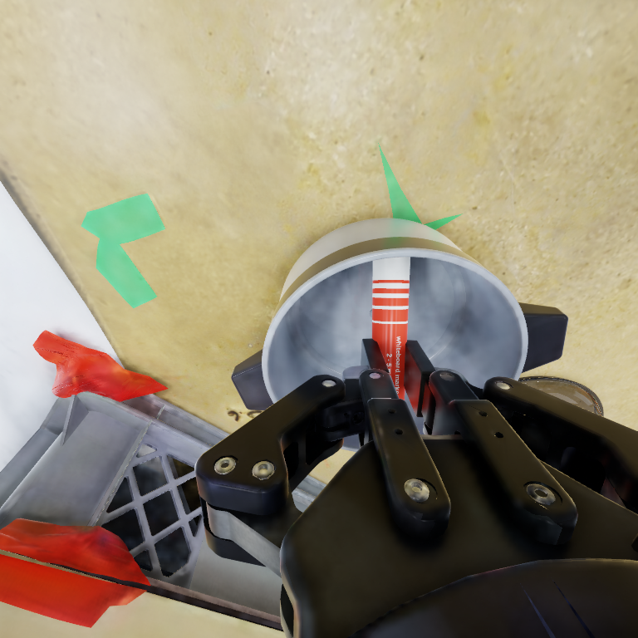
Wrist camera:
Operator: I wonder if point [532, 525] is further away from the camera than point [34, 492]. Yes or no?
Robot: No.
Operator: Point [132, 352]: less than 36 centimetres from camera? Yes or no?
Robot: Yes.
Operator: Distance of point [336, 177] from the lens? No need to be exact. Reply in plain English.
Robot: Estimated at 17 centimetres.
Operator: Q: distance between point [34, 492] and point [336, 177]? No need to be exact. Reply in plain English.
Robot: Close to 24 centimetres.
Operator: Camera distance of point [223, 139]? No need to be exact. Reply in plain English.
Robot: Looks like 16 centimetres.
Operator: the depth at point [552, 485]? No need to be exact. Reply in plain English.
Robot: Maybe 7 centimetres.
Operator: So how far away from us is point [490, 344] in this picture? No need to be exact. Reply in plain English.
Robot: Estimated at 18 centimetres.
